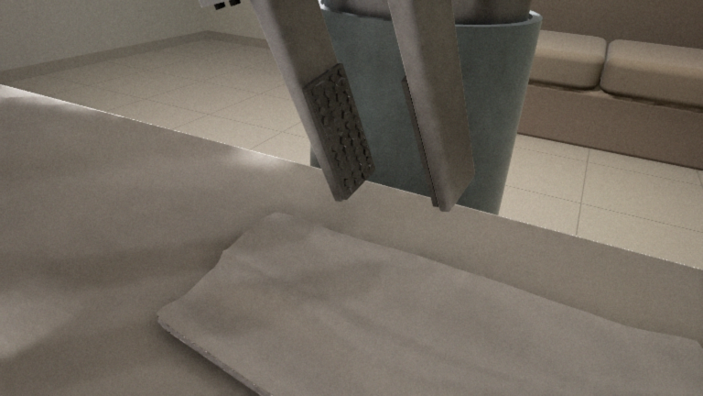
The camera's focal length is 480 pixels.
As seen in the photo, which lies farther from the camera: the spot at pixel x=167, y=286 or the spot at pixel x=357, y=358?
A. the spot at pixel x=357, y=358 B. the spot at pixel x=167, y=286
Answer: B
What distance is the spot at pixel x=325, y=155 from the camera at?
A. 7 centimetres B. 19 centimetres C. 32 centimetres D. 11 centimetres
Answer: B
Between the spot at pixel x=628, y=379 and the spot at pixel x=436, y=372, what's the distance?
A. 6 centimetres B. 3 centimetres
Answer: A
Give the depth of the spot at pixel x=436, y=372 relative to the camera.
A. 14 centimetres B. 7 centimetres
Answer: A
